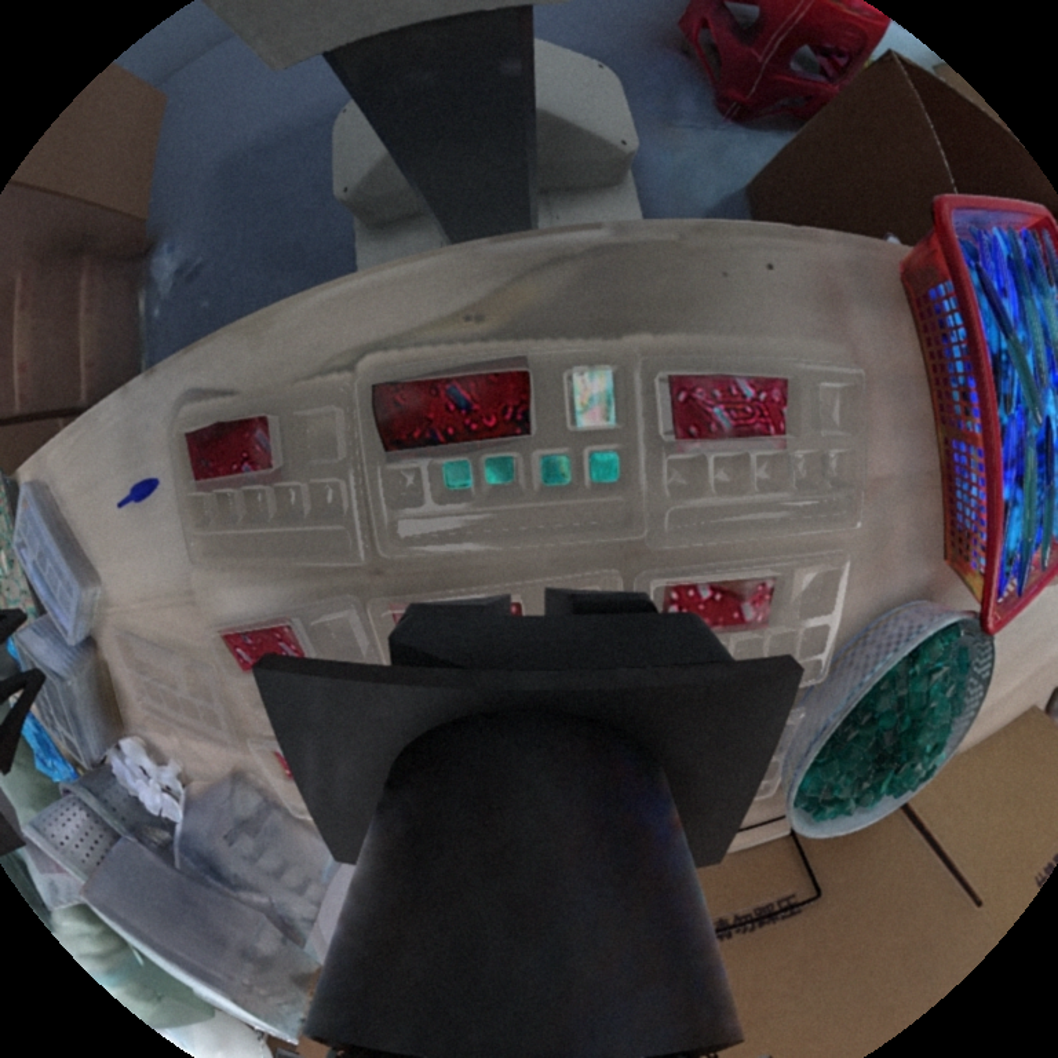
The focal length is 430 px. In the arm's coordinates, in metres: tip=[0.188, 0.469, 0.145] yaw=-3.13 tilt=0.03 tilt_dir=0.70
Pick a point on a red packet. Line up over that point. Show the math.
Red packet: at (745, 605)
Where the gripper would land: (531, 547)
Error right in the picture ≈ 0.133 m
Error up in the picture ≈ -0.034 m
Picture right, in the arm's axes = (cos(yaw), sin(yaw)) = (cos(-3.13), sin(-3.13)) = (-1.000, -0.012)
Picture up, in the arm's axes = (-sin(yaw), cos(yaw)) = (0.012, -1.000)
Move = error right × picture right + error up × picture up = 0.133 × (-1.000, -0.012) + (-0.034) × (0.012, -1.000) = (-0.133, 0.032) m
Goal = tip + move = (0.188, 0.469) + (-0.133, 0.032) = (0.055, 0.501) m
Length of the move = √((-0.133)² + 0.032²) = 0.137 m
Lined up before moving (within 0.02 m)? 0.137 ≥ 0.02, so no
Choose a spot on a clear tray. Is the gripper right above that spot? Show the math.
Clear tray: at (244, 532)
Where the gripper would land: (531, 547)
Error right in the picture ≈ -0.183 m
Error up in the picture ≈ 0.010 m
Picture right, in the arm's axes = (cos(yaw), sin(yaw)) = (cos(-3.13), sin(-3.13)) = (-1.000, -0.012)
Picture up, in the arm's axes = (-sin(yaw), cos(yaw)) = (0.012, -1.000)
Move = error right × picture right + error up × picture up = -0.183 × (-1.000, -0.012) + 0.010 × (0.012, -1.000) = (0.183, -0.008) m
Goal = tip + move = (0.188, 0.469) + (0.183, -0.008) = (0.371, 0.461) m
Length of the move = √(0.183² + (-0.008)²) = 0.183 m
Lined up (within 0.02 m)? 0.183 ≥ 0.02, so no
